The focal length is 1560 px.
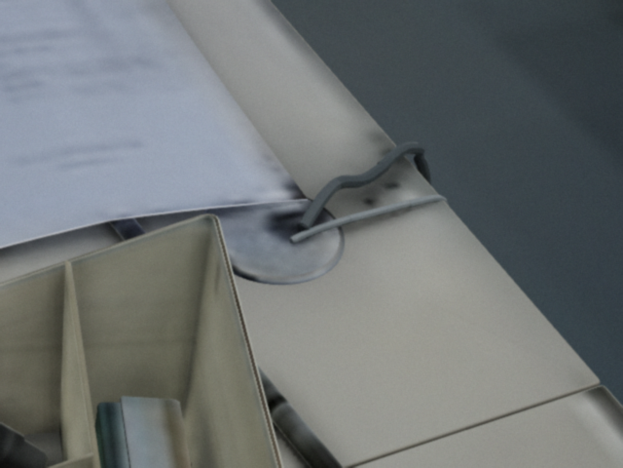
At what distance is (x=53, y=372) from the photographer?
65.8cm

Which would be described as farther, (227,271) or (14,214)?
(14,214)

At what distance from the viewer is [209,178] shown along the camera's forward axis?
821 mm

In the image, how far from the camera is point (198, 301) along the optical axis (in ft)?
2.128

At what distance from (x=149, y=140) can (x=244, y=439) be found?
0.989 feet

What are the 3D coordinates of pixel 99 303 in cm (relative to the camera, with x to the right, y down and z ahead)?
(-8.7, 2.8, 63.9)

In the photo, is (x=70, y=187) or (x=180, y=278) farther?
(x=70, y=187)

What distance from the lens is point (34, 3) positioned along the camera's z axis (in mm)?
920

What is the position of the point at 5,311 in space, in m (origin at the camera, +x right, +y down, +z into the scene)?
(-0.124, 0.031, 0.631)

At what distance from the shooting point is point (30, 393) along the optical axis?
2.173 feet

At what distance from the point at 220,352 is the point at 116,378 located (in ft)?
0.251

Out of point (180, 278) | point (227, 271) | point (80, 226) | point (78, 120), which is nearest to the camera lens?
point (227, 271)

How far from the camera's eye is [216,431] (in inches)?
24.46

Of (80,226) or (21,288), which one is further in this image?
(80,226)

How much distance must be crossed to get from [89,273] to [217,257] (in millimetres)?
55

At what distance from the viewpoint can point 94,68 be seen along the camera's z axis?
882mm

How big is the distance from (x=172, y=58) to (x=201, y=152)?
0.298ft

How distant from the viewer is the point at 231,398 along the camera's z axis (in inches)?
23.32

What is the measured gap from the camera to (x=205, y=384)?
2.102ft

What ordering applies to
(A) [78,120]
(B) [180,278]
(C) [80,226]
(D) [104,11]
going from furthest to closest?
(D) [104,11] > (A) [78,120] > (C) [80,226] > (B) [180,278]

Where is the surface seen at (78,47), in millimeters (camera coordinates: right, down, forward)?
(-133, -107, 895)

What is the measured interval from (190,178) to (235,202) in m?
0.028

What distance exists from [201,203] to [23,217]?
0.091 metres
